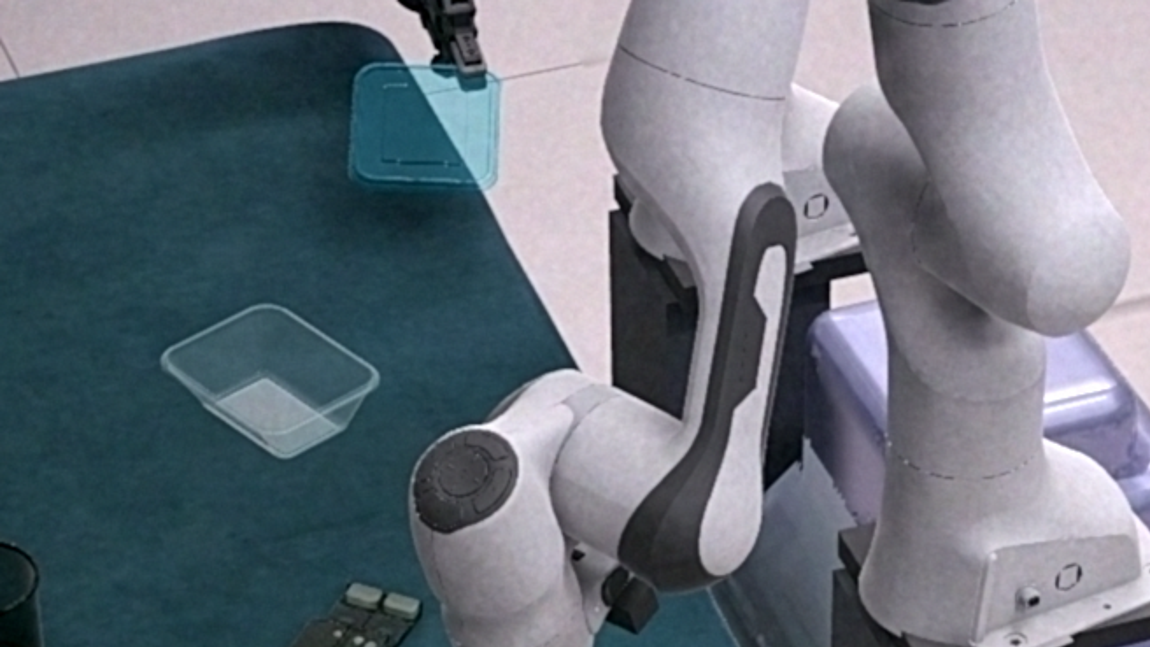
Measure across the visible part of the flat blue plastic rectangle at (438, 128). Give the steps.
Physical span: about 11.7 cm
Edges: (350, 124), (499, 132)
Span in pixels = sqrt((499 - 350)^2 + (132 - 124)^2) = 149 px
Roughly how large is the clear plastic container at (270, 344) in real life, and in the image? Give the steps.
Physical span: about 13.7 cm
Edges: (205, 329), (346, 427)
Span in pixels = sqrt((346 - 205)^2 + (427 - 329)^2) = 172 px
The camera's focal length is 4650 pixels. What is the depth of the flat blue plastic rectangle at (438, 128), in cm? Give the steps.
Depth = focal length * physical span / span in pixels = 4650 * 11.7 / 149 = 365.1 cm
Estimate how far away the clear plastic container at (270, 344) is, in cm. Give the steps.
Depth = focal length * physical span / span in pixels = 4650 * 13.7 / 172 = 370.4 cm
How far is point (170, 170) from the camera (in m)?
3.786
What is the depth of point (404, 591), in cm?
337.1
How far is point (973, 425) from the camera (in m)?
3.204
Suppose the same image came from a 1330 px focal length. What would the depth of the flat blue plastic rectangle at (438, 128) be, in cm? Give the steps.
Depth = focal length * physical span / span in pixels = 1330 * 11.7 / 149 = 104.4 cm
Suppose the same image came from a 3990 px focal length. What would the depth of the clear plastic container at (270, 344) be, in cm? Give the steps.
Depth = focal length * physical span / span in pixels = 3990 * 13.7 / 172 = 317.8 cm
